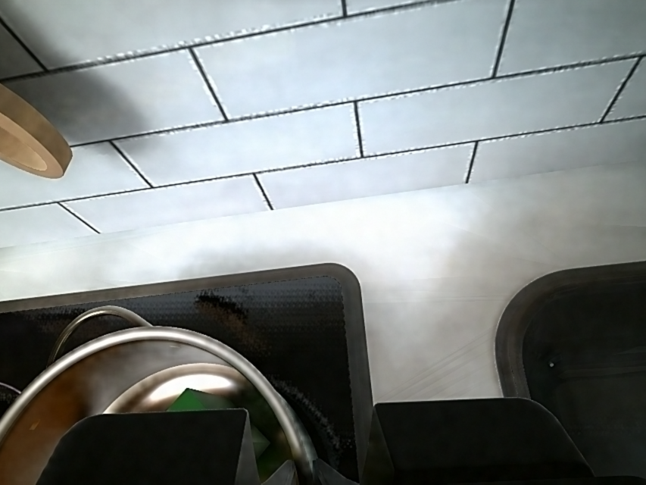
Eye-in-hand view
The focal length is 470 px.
Looking at this photo, would you say the spot at pixel (215,204) is nearer to the camera than the spot at pixel (88,74)? Reply YES or NO.
NO
So how far away from us is the spot at pixel (437,258) in this picture, in m?
Somewhere near 0.224 m.
Where along the depth axis is the spot at pixel (553,242), counting from the camera, in m?
0.219 m from the camera.
What distance is there between the spot at pixel (437,258) and the spot at pixel (488,351), in m?
It comes to 0.047 m.
Between the spot at pixel (501,39) and the spot at pixel (441,291), what's closest to the camera?
The spot at pixel (501,39) is nearer the lens.
The spot at pixel (488,351): more than 0.5 m from the lens or not? Reply YES or NO.
NO
